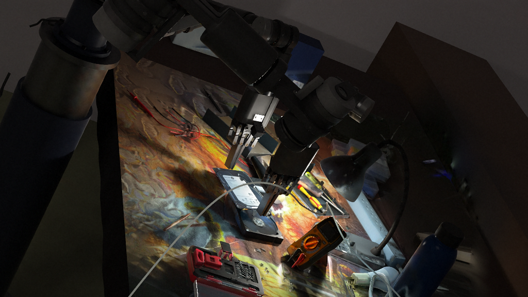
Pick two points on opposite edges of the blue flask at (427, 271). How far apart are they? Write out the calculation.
True span ≈ 8.5 cm
Endpoints: (409, 259), (441, 281)
Span in pixels = sqrt((441 - 409)^2 + (281 - 259)^2) = 39 px
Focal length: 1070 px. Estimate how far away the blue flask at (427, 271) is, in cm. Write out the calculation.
Depth = focal length * true span / span in pixels = 1070 * 8.5 / 39 = 233.2 cm
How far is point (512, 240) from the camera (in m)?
2.95
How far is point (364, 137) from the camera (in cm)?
318.1
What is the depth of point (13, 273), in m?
2.59
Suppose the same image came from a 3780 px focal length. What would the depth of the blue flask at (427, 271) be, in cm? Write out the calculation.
Depth = focal length * true span / span in pixels = 3780 * 8.5 / 39 = 823.8 cm
